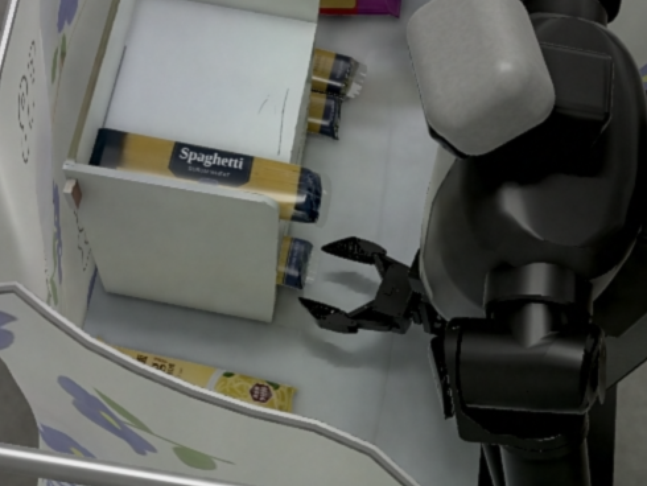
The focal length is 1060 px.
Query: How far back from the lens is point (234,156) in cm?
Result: 132 centimeters.
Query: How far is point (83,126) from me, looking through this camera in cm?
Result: 125 centimeters.
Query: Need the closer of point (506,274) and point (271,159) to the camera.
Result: Point (506,274).
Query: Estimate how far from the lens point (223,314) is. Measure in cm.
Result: 160 centimeters.
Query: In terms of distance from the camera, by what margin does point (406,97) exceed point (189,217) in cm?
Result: 48 centimeters.
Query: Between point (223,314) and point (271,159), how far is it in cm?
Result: 35 centimeters.
